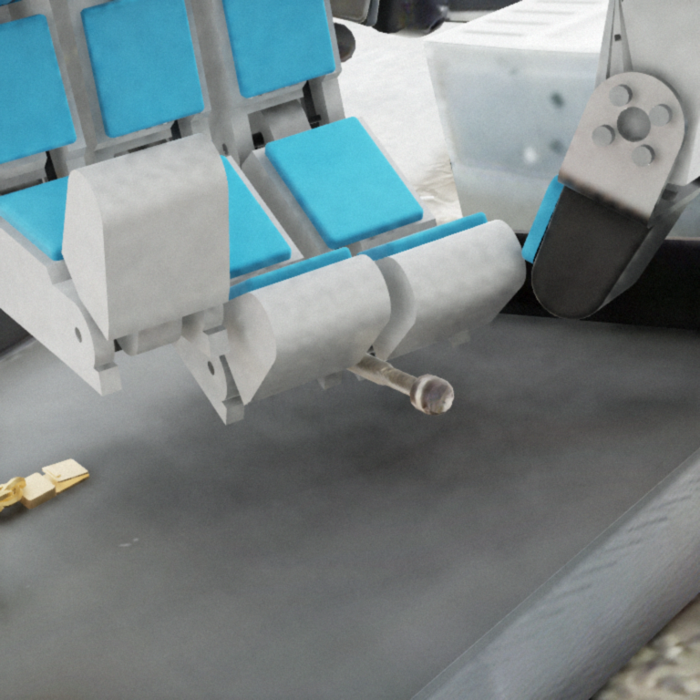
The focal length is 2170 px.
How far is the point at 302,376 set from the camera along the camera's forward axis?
1.368ft

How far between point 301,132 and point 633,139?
3.69 inches

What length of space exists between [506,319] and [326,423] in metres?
0.056

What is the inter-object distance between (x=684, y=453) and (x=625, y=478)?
13 millimetres

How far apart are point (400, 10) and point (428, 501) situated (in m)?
0.273

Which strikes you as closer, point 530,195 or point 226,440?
point 226,440

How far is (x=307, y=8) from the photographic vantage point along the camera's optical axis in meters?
0.458

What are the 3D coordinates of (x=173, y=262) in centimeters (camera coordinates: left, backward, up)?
(3.1, -38.1, 1.5)

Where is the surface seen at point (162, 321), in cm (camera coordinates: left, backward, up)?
(3.4, -38.8, 0.5)

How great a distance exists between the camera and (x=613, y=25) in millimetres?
387

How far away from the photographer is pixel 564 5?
0.534m

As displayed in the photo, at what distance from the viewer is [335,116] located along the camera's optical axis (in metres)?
0.474

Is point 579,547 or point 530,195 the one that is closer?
point 579,547

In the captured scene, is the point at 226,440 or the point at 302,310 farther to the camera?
the point at 226,440

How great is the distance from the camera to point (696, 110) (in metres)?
0.385

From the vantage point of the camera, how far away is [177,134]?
1.517 ft

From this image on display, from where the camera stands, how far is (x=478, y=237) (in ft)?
1.358
